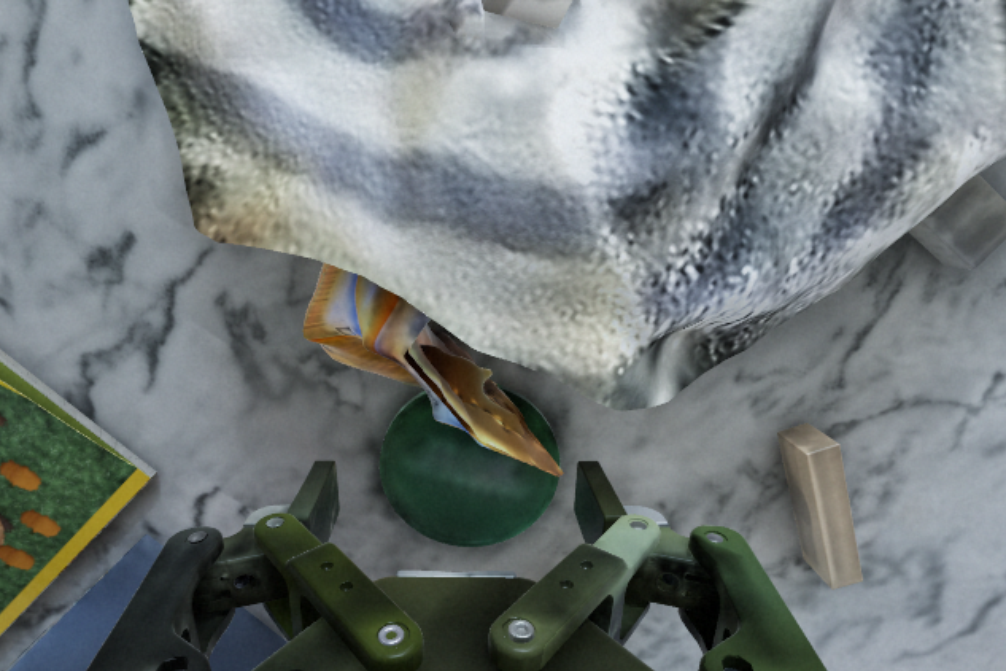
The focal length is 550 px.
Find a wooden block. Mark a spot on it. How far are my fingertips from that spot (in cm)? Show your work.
Where the fingertips would meet: at (457, 468), depth ≈ 20.9 cm
Wooden block: at (801, 455), depth ≈ 24.2 cm
Forward = object depth − fingertip depth = 24.2 − 20.9 = 3.3 cm
Right of the fingertips ≈ 15.3 cm
Down from the fingertips ≈ 0.0 cm
Total distance = √(forward² + right² + down²) = √(3.3² + 15.3² + 0.0²) = 15.7 cm
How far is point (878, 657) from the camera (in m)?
0.305
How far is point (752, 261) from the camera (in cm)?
17.0
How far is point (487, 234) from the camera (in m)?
0.149
